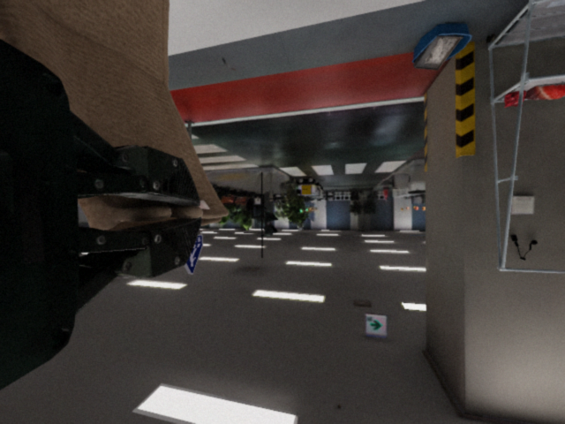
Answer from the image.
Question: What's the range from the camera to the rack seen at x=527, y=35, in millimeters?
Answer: About 1277 mm from the camera.

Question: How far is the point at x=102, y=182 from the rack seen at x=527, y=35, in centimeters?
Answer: 205.1 cm or so.

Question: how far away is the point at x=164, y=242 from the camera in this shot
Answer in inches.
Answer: It's about 5.4 in away.

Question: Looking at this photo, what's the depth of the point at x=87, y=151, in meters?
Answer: 0.096 m from the camera.

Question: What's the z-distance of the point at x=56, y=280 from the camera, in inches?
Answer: Depth: 2.5 in.

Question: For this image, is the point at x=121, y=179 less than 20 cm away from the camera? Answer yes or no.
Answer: Yes.

